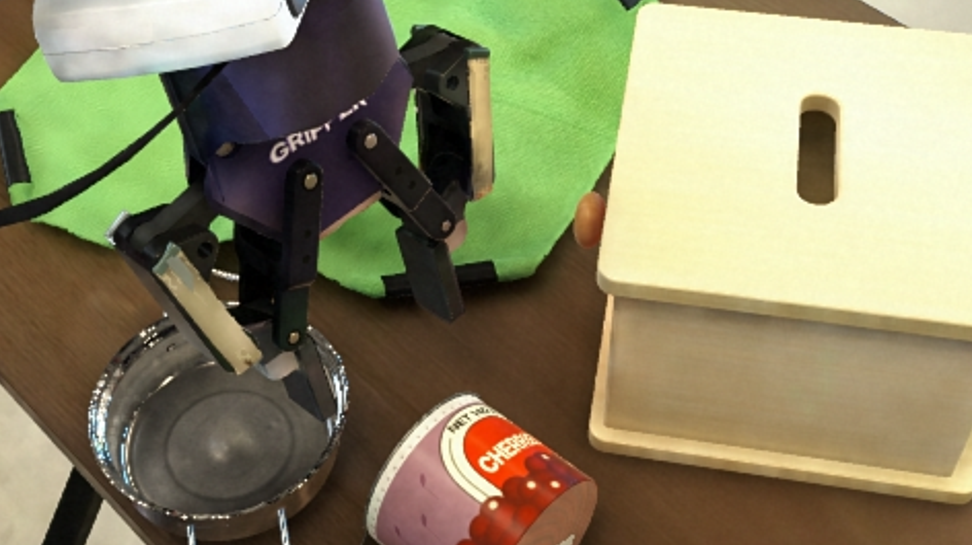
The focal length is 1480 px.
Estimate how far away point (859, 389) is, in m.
0.539
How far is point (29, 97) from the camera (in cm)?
72.4
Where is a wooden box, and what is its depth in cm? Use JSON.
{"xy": [868, 227], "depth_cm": 52.3}
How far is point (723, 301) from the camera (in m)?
0.507
